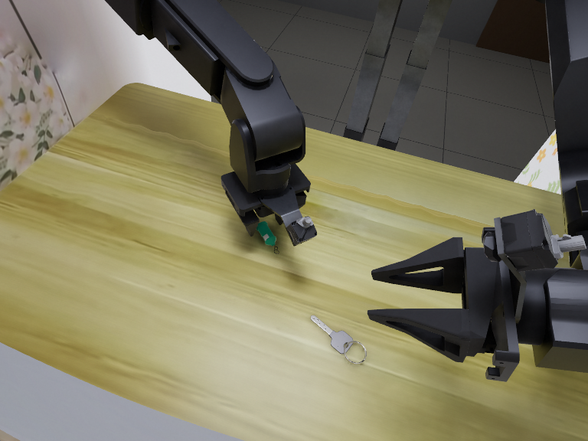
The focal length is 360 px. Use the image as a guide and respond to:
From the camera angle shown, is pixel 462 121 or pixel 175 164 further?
pixel 462 121

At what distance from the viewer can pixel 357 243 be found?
0.55 m

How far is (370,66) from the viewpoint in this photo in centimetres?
82.1

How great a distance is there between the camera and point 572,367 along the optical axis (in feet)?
0.83

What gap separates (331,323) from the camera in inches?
18.23

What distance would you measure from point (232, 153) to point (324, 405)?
0.31 m

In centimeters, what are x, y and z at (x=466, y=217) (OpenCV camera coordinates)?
(28.9, -0.4, 60.0)

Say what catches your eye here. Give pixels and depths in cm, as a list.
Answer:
- green charm [270,241]: 51.6 cm
- keyring [343,339]: 44.7 cm

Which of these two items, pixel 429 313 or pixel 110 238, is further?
pixel 110 238

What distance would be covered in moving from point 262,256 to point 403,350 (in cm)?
22.5

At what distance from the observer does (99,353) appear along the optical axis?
414 millimetres

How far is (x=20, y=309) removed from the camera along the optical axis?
0.44 meters

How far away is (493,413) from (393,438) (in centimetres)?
12.5

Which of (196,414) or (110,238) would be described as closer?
(196,414)

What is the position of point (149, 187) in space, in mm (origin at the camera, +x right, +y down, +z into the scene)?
(-233, -54, 579)

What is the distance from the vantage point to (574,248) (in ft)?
0.62

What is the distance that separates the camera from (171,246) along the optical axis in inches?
20.18

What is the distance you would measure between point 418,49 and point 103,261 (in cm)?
72.5
